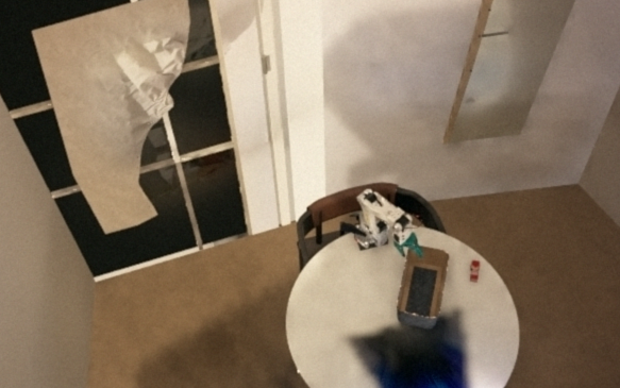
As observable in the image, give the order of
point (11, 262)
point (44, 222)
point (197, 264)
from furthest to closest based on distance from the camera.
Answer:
1. point (197, 264)
2. point (44, 222)
3. point (11, 262)

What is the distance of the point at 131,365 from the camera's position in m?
3.24

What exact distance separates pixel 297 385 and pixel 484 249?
1039 millimetres

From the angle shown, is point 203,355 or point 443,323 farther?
point 203,355

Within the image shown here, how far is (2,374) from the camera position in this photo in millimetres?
2298

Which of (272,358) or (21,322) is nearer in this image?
(21,322)

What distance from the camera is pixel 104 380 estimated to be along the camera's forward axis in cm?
320.3

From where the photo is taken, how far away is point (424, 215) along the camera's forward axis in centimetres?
285.5

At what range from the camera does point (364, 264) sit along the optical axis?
264.6cm

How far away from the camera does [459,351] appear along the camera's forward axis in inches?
96.71

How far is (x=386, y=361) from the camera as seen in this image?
2441 millimetres

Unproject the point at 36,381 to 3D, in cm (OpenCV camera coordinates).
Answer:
(-91.6, 62.7, 258.9)

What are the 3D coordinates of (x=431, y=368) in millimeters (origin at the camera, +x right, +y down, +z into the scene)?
(371, 535, 2426)

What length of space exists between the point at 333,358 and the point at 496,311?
54.3cm

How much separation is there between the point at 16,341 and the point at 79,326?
2.363ft

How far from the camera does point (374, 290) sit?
2.59 metres

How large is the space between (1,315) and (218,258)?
130.7 centimetres
